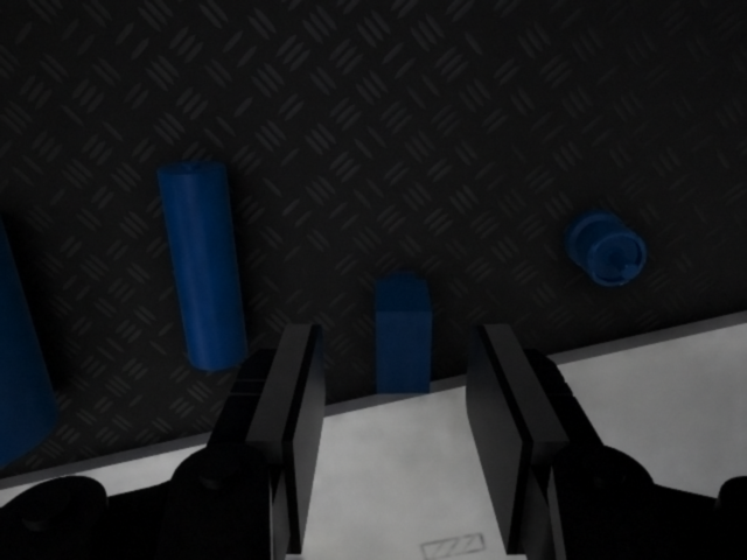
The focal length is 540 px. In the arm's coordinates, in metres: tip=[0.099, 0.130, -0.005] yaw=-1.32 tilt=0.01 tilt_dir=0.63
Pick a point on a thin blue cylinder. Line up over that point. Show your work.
Thin blue cylinder: pixel (195, 270)
Going straight down, the gripper lands at: (395, 349)
Offset right in the picture ≈ -0.045 m
Offset up in the picture ≈ 0.014 m
Picture right, in the arm's axes = (cos(yaw), sin(yaw)) = (cos(-1.32), sin(-1.32)) = (0.248, -0.969)
Picture up, in the arm's axes = (-sin(yaw), cos(yaw)) = (0.969, 0.248)
Move = offset right · picture right + offset up · picture up = -0.045 · (0.248, -0.969) + 0.014 · (0.969, 0.248) = (0.002, 0.047) m
Target = tip + move = (0.099, 0.130) + (0.002, 0.047) = (0.101, 0.177) m
Distance to move = √(0.002² + 0.047²) = 0.047 m
Lined up before the move (within 0.02 m)? 0.047 ≥ 0.02, so no
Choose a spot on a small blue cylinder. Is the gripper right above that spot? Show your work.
Small blue cylinder: pixel (602, 239)
Going straight down, the gripper lands at: (395, 349)
Offset right in the picture ≈ 0.047 m
Offset up in the picture ≈ 0.022 m
Picture right, in the arm's axes = (cos(yaw), sin(yaw)) = (cos(-1.32), sin(-1.32)) = (0.248, -0.969)
Picture up, in the arm's axes = (-sin(yaw), cos(yaw)) = (0.969, 0.248)
Move = offset right · picture right + offset up · picture up = 0.047 · (0.248, -0.969) + 0.022 · (0.969, 0.248) = (0.033, -0.040) m
Target = tip + move = (0.099, 0.130) + (0.033, -0.040) = (0.132, 0.090) m
Distance to move = √(0.033² + (-0.040)²) = 0.052 m
Lined up (within 0.02 m)? 0.052 ≥ 0.02, so no
